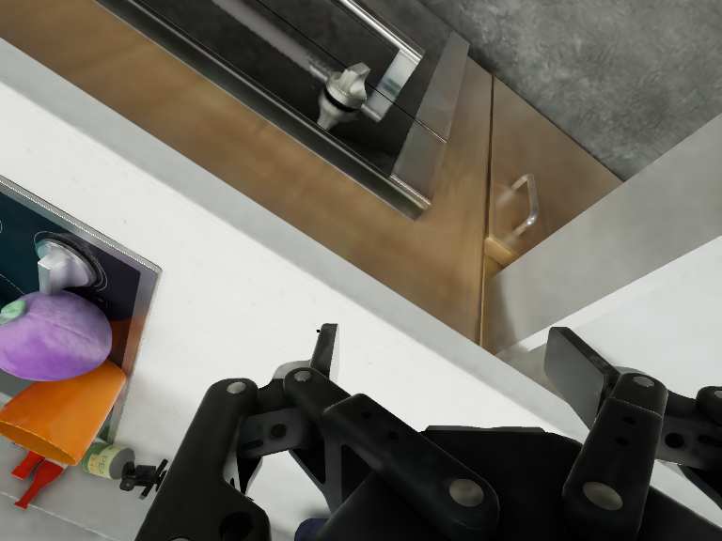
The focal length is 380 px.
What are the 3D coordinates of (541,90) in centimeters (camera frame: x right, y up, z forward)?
(42.4, 42.4, 89.6)

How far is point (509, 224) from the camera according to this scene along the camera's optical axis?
436 mm

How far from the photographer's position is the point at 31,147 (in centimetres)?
20.9

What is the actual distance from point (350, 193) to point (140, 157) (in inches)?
6.19

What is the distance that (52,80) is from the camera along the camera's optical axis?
8.00 inches

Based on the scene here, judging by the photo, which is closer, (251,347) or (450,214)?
(251,347)

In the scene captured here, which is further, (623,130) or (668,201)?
(623,130)

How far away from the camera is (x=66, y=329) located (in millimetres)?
253

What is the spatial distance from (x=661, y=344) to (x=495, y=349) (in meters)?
0.20

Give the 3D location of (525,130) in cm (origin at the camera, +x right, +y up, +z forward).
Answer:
(29.9, 25.6, 69.4)

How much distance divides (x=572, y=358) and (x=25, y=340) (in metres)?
0.31

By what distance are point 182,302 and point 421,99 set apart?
1.133ft

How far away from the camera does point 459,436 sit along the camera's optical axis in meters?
0.09

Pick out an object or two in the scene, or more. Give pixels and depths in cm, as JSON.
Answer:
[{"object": "purple plush eggplant", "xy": [68, 349], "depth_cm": 25.2}, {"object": "stove knob", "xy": [63, 273], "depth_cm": 25.9}, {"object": "red bottle", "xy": [45, 471], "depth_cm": 54.1}, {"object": "oven knob", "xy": [351, 91], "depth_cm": 32.9}]

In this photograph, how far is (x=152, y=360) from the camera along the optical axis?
35.0 centimetres

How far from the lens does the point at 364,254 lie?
284 mm

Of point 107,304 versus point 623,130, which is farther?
point 623,130

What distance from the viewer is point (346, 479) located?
0.10 m
